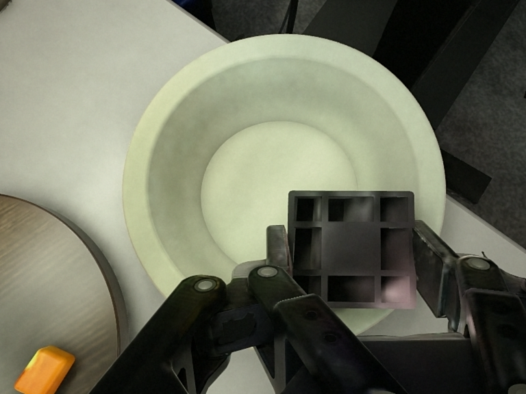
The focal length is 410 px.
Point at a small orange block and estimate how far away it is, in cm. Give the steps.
Location: (48, 366)
Edges: (29, 363), (60, 382)
Size in the image = √((60 − 29)² + (382 − 363)²) = 36 px
Actual size ≈ 1.8 cm
Distance = focal length × actual size / size in the image = 410 × 1.8 / 36 = 20.5 cm
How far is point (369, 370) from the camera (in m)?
0.077
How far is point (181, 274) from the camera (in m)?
0.192
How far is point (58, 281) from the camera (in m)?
0.212
